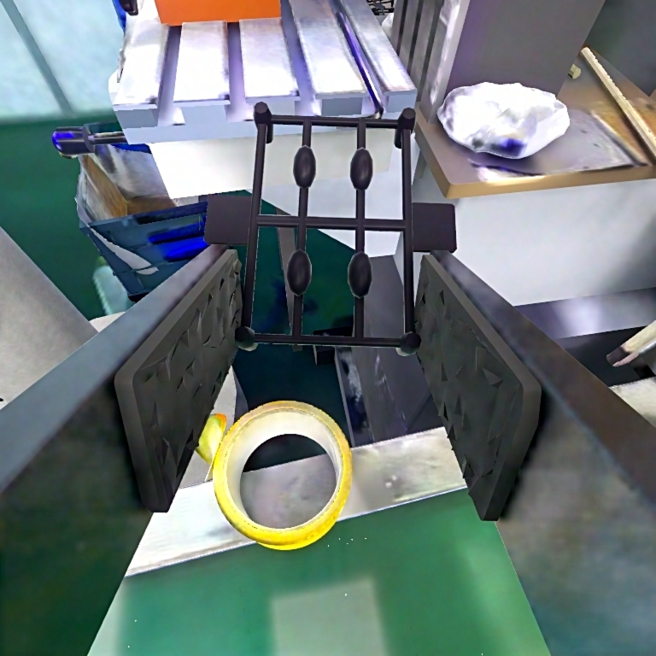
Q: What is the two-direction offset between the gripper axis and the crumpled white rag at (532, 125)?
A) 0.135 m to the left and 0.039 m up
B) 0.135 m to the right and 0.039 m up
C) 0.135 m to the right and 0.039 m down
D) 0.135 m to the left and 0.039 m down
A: B
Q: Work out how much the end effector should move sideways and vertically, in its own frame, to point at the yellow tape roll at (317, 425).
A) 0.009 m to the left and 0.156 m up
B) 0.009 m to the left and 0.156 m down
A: B
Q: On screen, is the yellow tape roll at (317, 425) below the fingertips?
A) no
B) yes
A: B
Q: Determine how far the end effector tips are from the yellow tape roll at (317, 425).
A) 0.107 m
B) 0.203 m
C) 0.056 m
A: B
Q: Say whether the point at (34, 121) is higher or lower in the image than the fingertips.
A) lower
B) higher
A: B
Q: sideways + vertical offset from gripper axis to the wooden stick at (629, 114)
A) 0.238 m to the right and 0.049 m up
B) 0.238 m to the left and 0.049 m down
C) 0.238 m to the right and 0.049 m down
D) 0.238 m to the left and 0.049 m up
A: A
